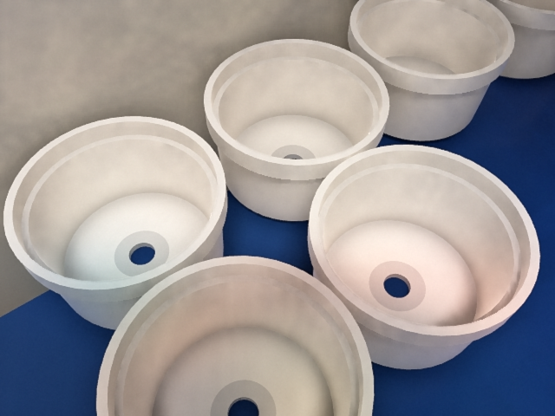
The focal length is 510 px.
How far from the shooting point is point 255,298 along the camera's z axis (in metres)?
0.115

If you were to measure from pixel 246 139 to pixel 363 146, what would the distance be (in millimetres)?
50

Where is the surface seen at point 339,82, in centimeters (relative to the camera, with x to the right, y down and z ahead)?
(1.9, -3.8, 15.5)

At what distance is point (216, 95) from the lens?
0.473ft

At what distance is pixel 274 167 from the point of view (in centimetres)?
12.5

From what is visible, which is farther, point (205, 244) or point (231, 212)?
point (231, 212)

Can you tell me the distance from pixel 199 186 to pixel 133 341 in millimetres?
50

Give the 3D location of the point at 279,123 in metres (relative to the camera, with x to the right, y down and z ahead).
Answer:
(0.001, -0.028, 0.169)

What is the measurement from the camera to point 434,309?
0.427 feet

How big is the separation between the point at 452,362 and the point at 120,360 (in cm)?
7.9

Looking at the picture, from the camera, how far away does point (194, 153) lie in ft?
0.430

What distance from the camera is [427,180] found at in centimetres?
13.1

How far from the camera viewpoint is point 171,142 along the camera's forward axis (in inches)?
5.25

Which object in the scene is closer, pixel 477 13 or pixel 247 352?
pixel 247 352

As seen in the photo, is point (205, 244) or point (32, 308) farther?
point (32, 308)

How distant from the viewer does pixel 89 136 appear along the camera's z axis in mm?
131

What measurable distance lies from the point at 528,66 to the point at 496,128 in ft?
0.093
